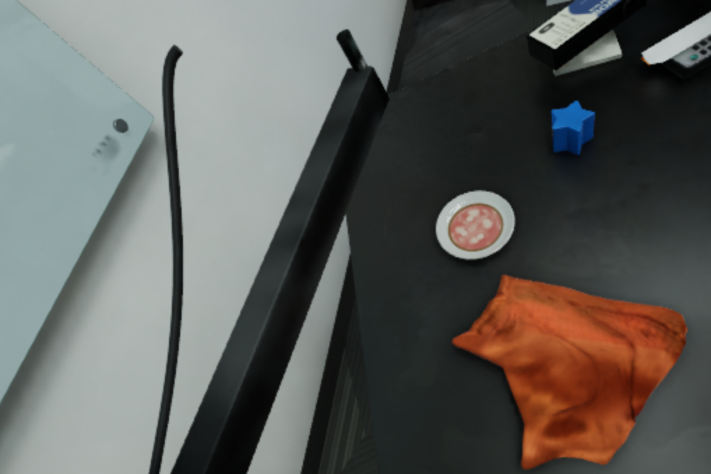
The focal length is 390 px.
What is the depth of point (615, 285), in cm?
36.9
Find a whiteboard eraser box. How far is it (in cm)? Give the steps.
Position in the image: (563, 48)
Edge pixels: (572, 1), (600, 39)
Apparent size = √((600 − 572)² + (39 − 1)²) = 47 px
Actual size ≈ 5.8 cm
Depth = focal length × actual size ÷ apparent size = 390 × 5.8 ÷ 47 = 48.1 cm
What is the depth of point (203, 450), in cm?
17.3
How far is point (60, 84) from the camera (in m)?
0.572
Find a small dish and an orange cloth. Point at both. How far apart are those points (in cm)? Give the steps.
Small dish: pixel (458, 223), depth ≈ 45.6 cm
Orange cloth: pixel (590, 411), depth ≈ 32.0 cm
Gap in the image plane ≈ 18.5 cm
Depth gap = 45.6 − 32.0 = 13.6 cm
Total distance = √(gap in the image plane² + depth gap²) = √(18.5² + 13.6²) = 23.0 cm
